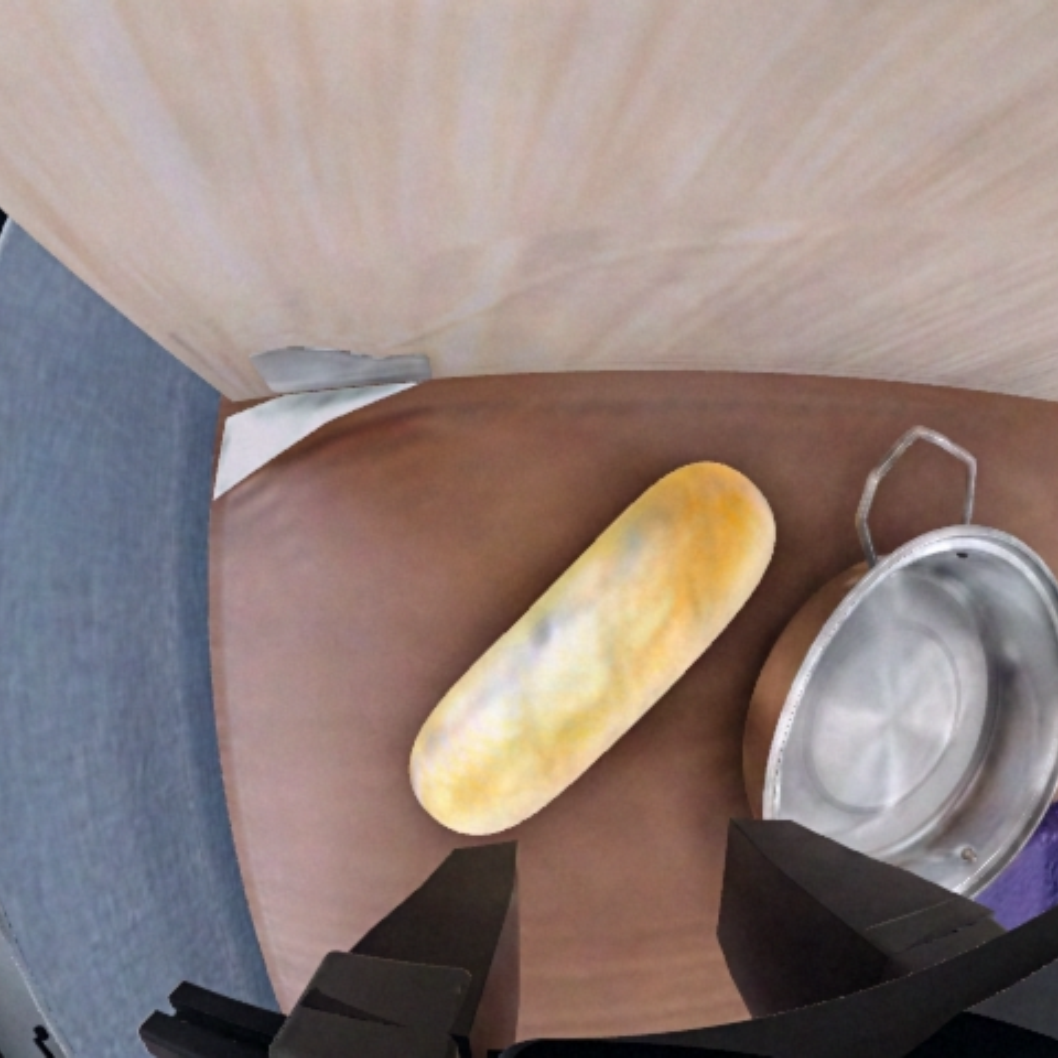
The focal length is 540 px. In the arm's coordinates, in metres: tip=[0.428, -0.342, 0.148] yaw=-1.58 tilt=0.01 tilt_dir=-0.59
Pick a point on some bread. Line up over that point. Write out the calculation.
Bread: pixel (492, 735)
Spot straight below the gripper: (598, 780)
Gap right in the picture ≈ -0.022 m
Gap up in the picture ≈ 0.020 m
Picture right, in the arm's axes = (cos(yaw), sin(yaw)) = (cos(-1.58), sin(-1.58)) = (-0.009, -1.000)
Picture up, in the arm's axes = (-sin(yaw), cos(yaw)) = (1.000, -0.009)
Move = gap right * picture right + gap up * picture up = -0.022 * (-0.009, -1.000) + 0.020 * (1.000, -0.009) = (0.020, 0.022) m
Goal = tip + move = (0.428, -0.342) + (0.020, 0.022) = (0.448, -0.320) m
Distance to move = sqrt(0.020^2 + 0.022^2) = 0.030 m
Lined up before moving (within 0.02 m)? 0.030 >= 0.02, so no
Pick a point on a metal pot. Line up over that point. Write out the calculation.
Metal pot: pixel (924, 739)
Spot straight below the gripper: (598, 780)
Gap right in the picture ≈ 0.096 m
Gap up in the picture ≈ 0.001 m
Picture right, in the arm's axes = (cos(yaw), sin(yaw)) = (cos(-1.58), sin(-1.58)) = (-0.009, -1.000)
Picture up, in the arm's axes = (-sin(yaw), cos(yaw)) = (1.000, -0.009)
Move = gap right * picture right + gap up * picture up = 0.096 * (-0.009, -1.000) + 0.001 * (1.000, -0.009) = (0.000, -0.096) m
Goal = tip + move = (0.428, -0.342) + (0.000, -0.096) = (0.428, -0.438) m
Distance to move = sqrt(0.000^2 + (-0.096)^2) = 0.096 m
Lined up before moving (within 0.02 m)? 0.096 >= 0.02, so no
